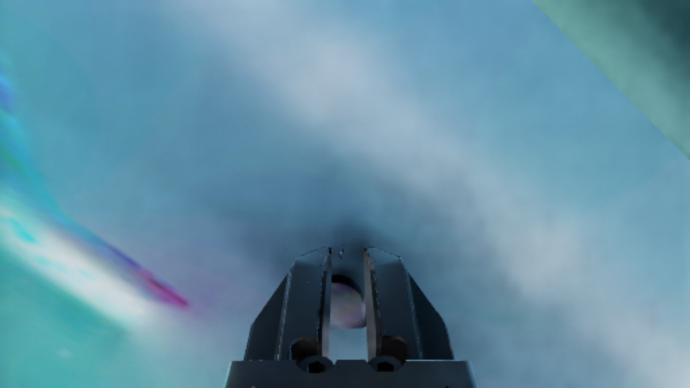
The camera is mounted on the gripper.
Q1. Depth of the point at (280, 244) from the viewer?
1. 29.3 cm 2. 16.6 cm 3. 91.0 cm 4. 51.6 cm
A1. 2

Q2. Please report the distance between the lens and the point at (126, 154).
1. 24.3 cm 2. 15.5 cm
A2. 2

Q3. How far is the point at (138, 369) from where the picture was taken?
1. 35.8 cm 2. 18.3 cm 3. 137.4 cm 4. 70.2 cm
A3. 2

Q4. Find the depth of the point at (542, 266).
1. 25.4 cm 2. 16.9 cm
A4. 2

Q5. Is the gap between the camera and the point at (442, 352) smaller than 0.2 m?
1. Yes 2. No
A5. 1

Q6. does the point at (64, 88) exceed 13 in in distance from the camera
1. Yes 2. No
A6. 2

